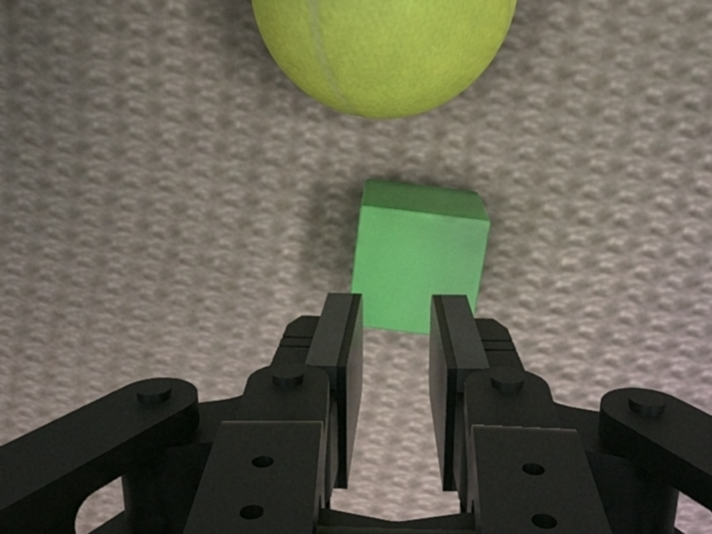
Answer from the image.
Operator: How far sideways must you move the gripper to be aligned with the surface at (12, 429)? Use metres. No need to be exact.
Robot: 0.14 m left.
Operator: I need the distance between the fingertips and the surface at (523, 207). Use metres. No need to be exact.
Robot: Roughly 0.11 m.
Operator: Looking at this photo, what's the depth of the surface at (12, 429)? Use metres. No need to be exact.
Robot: Roughly 0.29 m.
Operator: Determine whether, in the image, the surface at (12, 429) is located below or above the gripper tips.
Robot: Below.
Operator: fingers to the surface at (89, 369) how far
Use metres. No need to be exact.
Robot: Roughly 0.16 m.
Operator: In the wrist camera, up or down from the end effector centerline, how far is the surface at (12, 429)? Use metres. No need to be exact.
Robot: 0.08 m down.
